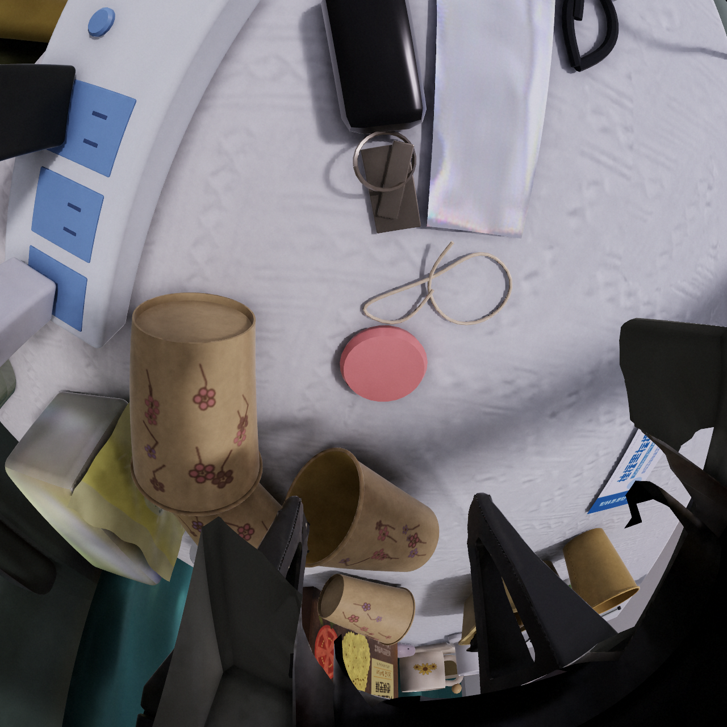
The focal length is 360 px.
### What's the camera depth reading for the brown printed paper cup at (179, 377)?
around 4.5 inches

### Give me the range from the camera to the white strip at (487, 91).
around 3.9 inches

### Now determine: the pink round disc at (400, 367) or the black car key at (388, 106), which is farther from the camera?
the pink round disc

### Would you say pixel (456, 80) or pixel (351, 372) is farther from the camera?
pixel (351, 372)

